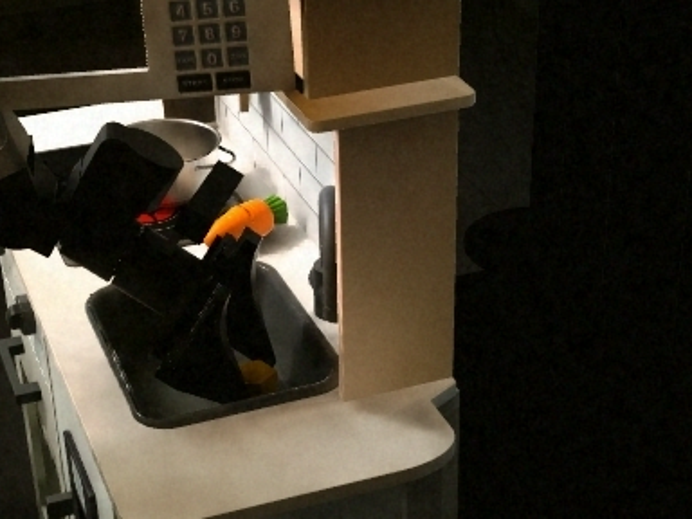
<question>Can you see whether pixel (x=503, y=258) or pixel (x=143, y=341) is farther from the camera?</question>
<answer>pixel (x=503, y=258)</answer>
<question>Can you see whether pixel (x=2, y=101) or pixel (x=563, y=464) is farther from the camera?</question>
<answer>pixel (x=563, y=464)</answer>
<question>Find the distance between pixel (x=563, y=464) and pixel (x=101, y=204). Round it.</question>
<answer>3 ft</answer>
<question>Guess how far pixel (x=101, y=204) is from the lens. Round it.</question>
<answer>4 ft</answer>
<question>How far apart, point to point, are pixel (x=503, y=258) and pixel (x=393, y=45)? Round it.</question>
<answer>5 ft</answer>
